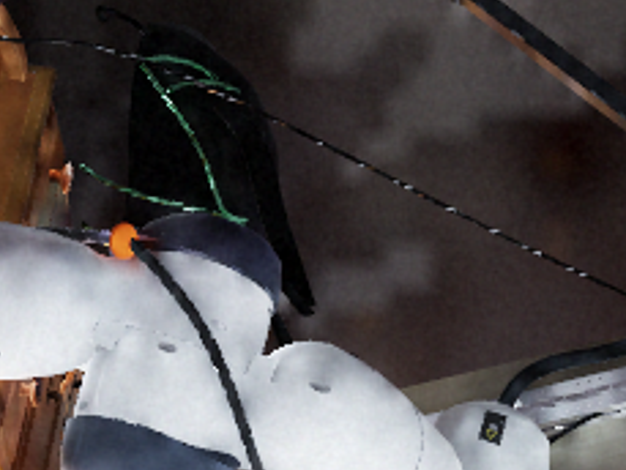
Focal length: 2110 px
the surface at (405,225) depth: 2.99 m.
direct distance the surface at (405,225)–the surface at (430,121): 0.17 m.
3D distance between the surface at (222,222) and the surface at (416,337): 1.47 m.
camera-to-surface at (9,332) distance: 1.40 m.
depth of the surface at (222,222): 1.47 m.
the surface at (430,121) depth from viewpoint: 3.07 m.
